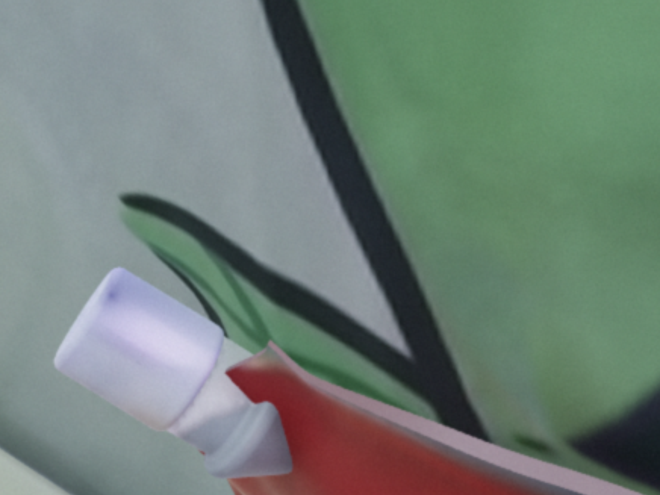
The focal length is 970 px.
Looking through the camera, point (597, 488) is about 11.3 cm away.
Looking through the camera, point (94, 365) is about 14.7 cm away.
Looking through the camera, point (71, 339) is about 14.6 cm away.
Looking through the camera, point (289, 451) is about 15.6 cm away.
Looking through the camera, point (132, 303) is about 14.8 cm away.
Looking through the camera, point (270, 407) is about 15.1 cm away.
Taking depth into account, point (94, 365) and point (289, 451) are 3.4 cm apart.
